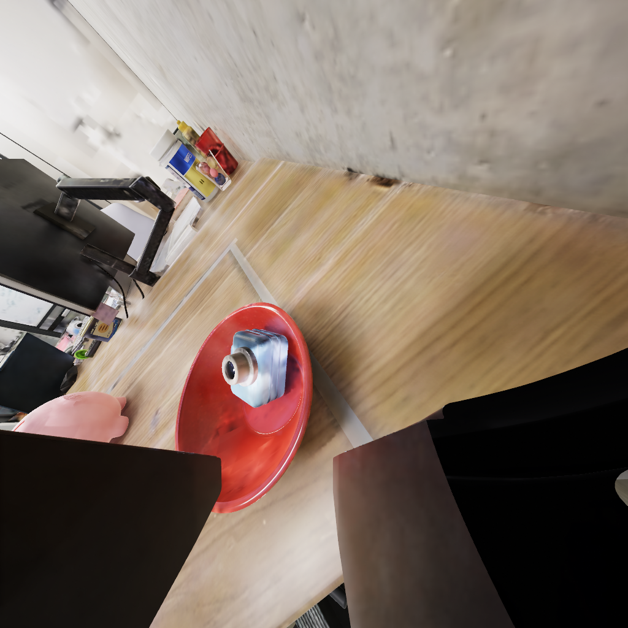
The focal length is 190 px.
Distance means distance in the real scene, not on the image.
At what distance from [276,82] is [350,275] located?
1.013 ft

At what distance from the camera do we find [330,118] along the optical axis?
0.797 feet

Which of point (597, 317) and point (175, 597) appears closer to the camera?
point (597, 317)

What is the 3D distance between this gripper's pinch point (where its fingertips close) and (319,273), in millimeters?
203

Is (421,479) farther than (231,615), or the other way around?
(231,615)

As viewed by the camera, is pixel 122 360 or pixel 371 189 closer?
pixel 371 189

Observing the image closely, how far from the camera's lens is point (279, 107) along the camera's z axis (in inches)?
12.20

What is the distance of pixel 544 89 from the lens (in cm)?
10.5

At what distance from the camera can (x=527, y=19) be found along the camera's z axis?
94mm

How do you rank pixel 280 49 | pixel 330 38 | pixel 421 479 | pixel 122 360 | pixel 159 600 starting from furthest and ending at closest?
1. pixel 122 360
2. pixel 280 49
3. pixel 330 38
4. pixel 159 600
5. pixel 421 479

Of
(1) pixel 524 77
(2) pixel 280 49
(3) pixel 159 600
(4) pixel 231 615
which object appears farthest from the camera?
(2) pixel 280 49

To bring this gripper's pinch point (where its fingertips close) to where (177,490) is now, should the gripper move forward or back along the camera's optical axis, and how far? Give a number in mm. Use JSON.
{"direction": "back", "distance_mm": 20}

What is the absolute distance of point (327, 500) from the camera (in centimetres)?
14.2

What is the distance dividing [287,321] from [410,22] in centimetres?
22.1

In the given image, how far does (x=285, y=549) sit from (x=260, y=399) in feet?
0.362

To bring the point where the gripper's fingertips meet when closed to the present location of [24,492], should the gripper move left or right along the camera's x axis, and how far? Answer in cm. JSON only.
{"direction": "left", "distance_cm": 2.0}

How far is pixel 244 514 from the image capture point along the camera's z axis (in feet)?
0.558

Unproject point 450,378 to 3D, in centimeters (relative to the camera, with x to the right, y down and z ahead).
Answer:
(9.6, 4.5, 13.2)

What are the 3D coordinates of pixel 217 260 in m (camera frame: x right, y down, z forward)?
(-0.214, -0.119, 0.416)

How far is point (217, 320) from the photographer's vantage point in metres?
0.320

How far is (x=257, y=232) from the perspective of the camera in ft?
1.209

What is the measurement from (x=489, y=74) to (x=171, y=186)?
150.9 centimetres

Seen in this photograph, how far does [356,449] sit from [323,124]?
368mm

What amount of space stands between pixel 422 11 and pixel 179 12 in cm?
48.3

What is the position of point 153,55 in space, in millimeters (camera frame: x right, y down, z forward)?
(-535, -859, 624)

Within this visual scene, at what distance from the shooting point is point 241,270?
1.124ft

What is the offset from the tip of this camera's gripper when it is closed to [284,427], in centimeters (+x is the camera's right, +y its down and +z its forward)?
(-1.6, 5.4, 11.4)
